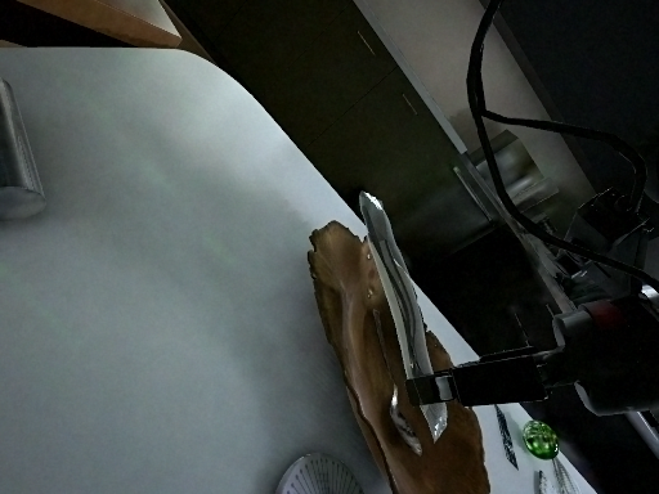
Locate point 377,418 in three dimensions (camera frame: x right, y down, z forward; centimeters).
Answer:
(4.6, 16.4, 33.8)

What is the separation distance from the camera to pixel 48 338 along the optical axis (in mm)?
184

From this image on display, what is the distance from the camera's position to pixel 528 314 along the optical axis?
75.90 inches

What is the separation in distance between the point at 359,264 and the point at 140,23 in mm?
368

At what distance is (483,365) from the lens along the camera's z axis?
248 mm

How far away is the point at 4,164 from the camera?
7.13 inches

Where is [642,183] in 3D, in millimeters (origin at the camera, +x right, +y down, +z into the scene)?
(163, -33, 185)

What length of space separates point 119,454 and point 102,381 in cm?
3.9

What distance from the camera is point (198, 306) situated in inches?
10.51

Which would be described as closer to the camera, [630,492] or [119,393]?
[119,393]

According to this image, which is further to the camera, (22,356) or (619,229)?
(619,229)

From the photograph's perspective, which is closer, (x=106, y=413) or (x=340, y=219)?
(x=106, y=413)

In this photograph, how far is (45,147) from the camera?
240 mm

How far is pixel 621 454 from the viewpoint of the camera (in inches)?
55.61

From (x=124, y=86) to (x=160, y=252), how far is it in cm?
18.2

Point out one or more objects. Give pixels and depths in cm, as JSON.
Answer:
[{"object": "black flat strip", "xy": [506, 435], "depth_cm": 61.5}, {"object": "plastic packaging", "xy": [376, 230], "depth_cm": 34.4}, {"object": "silver spoon", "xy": [398, 417], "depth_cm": 36.8}]

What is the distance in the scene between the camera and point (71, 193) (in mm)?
236

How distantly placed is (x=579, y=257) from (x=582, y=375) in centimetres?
8.1
